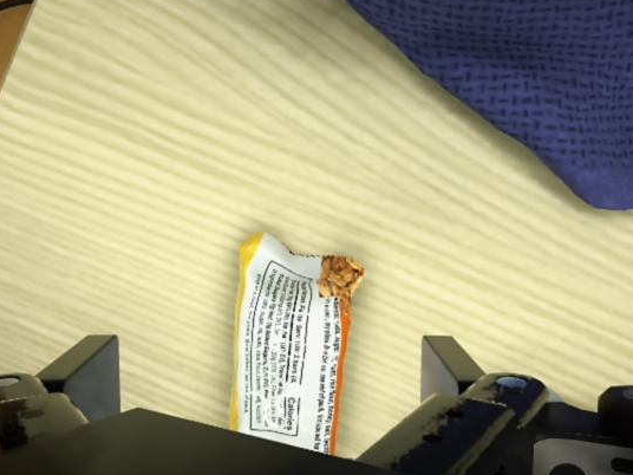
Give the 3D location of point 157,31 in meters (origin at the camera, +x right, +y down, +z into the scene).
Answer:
(-0.061, -0.079, 0.255)

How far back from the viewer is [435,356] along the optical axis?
13.9cm

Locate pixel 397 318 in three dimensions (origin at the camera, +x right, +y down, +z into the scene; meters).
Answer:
(0.032, 0.032, 0.265)

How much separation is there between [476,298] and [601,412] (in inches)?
6.34

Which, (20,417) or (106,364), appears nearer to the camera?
(20,417)

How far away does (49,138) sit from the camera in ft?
0.846

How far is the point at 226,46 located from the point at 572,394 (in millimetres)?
194

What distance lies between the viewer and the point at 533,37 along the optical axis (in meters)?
0.241

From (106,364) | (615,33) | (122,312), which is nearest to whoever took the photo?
(106,364)

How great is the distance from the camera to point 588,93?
0.813 ft

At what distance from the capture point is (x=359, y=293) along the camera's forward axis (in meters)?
0.264

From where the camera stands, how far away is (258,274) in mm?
246

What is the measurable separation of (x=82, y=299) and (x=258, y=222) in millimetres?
77

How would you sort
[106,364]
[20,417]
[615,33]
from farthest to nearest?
[615,33] → [106,364] → [20,417]

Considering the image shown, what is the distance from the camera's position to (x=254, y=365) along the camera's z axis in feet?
0.784

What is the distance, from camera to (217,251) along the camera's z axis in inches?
10.31

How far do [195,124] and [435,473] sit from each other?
0.211 meters

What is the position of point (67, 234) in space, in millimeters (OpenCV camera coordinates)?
(-98, -1, 261)

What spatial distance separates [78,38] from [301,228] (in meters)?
0.113

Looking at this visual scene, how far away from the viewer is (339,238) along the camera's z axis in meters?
0.262

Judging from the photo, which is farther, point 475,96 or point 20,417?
point 475,96

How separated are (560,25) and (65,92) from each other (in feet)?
0.606

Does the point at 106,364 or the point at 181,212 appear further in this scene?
the point at 181,212
